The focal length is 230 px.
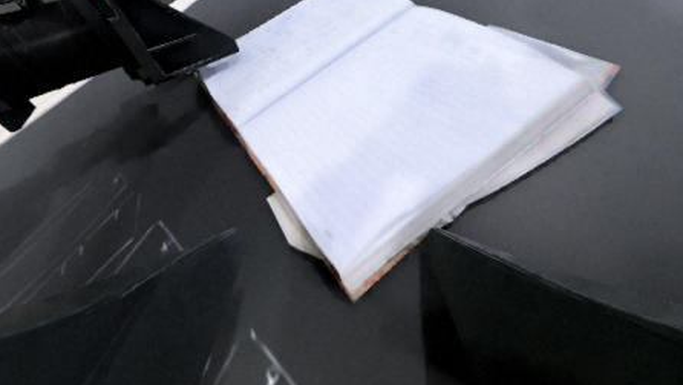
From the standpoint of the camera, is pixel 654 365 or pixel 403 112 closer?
pixel 654 365

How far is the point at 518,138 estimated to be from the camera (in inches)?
4.93

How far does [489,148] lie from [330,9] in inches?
9.17

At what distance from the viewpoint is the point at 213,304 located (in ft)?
0.28

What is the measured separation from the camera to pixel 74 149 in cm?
26.6

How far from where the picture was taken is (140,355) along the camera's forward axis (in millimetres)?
53

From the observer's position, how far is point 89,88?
0.36 meters

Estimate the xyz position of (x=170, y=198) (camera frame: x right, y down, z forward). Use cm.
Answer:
(-13.9, 0.4, 18.2)

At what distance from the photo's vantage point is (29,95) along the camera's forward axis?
187 millimetres

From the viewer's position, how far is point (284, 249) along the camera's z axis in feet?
0.45

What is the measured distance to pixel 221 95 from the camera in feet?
0.67

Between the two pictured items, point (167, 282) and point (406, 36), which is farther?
point (406, 36)

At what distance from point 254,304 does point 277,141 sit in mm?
105

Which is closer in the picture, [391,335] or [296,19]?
[391,335]

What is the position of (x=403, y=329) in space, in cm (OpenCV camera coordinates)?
(2.6, 5.8, 10.6)

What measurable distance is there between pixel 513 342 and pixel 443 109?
121mm

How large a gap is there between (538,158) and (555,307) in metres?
0.10
